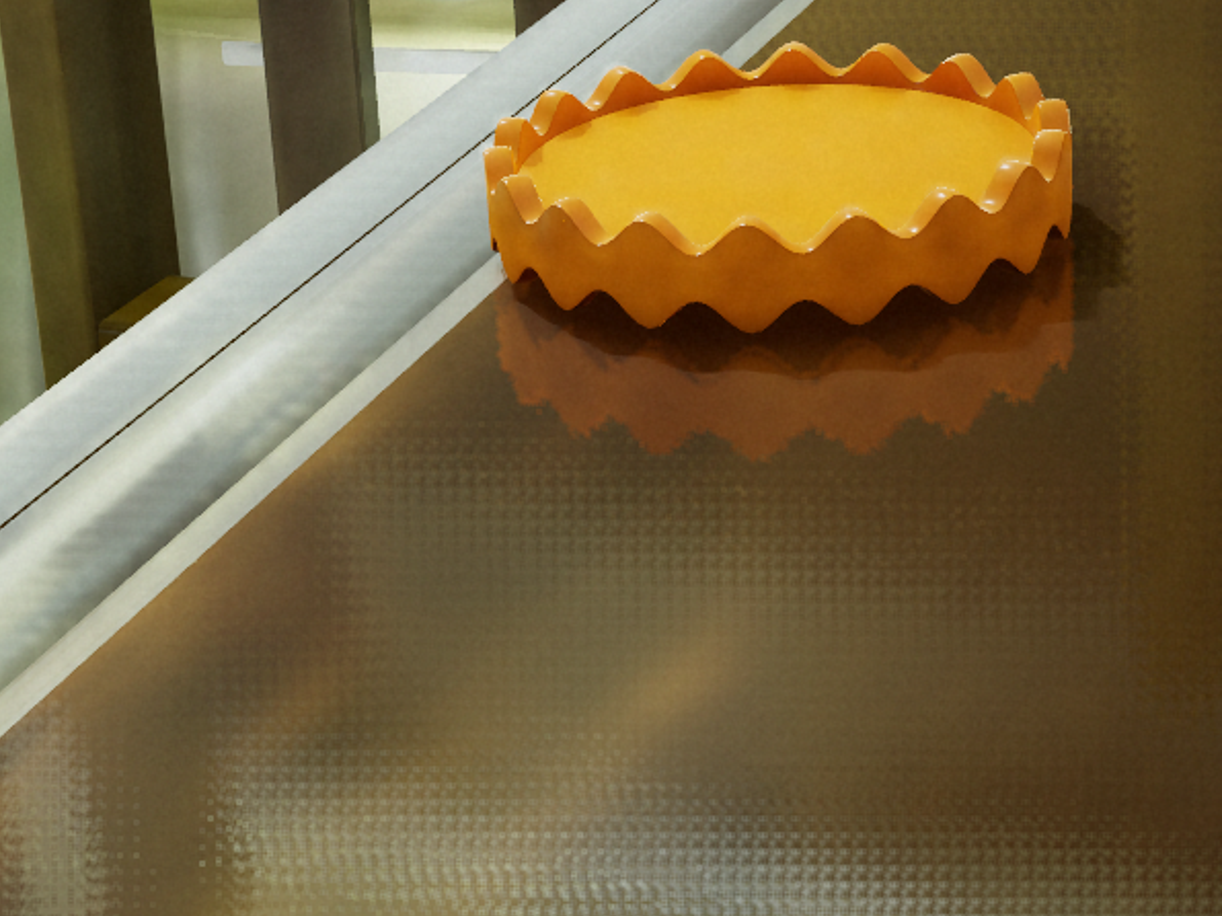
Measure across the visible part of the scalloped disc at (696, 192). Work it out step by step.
Physical size ≈ 3.1 cm
Edge pixels: (489, 208), (1071, 164)
Apparent size = √((1071 − 489)² + (208 − 164)²) = 584 px
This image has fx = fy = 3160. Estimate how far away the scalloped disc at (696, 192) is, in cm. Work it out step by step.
Depth = focal length × physical size ÷ apparent size = 3160 × 3.1 ÷ 584 = 16.8 cm
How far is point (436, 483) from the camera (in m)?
0.151
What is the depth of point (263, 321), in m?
0.181
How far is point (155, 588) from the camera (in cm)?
14.4
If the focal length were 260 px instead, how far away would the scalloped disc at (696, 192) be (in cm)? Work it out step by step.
Depth = focal length × physical size ÷ apparent size = 260 × 3.1 ÷ 584 = 1.4 cm
